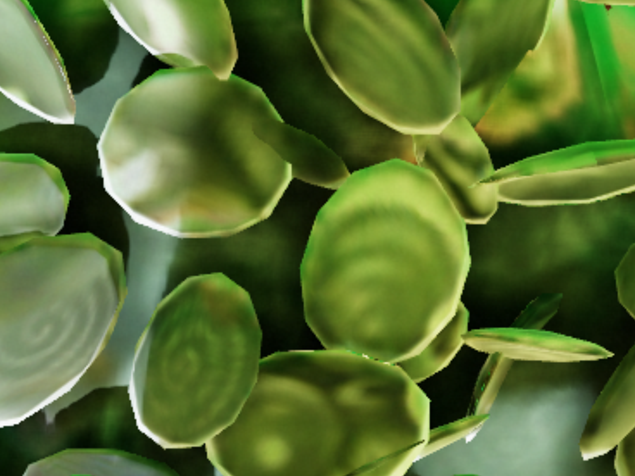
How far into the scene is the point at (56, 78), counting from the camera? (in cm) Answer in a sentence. The point at (56, 78) sits 9.7 cm from the camera.
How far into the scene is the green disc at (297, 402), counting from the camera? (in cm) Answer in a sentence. The green disc at (297, 402) sits 11.3 cm from the camera.
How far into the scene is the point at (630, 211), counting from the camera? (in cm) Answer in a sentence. The point at (630, 211) sits 12.4 cm from the camera.
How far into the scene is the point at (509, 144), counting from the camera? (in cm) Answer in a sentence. The point at (509, 144) sits 11.7 cm from the camera.
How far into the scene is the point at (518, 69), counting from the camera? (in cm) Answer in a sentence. The point at (518, 69) sits 11.4 cm from the camera.
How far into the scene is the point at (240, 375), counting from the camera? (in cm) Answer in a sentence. The point at (240, 375) sits 10.9 cm from the camera.
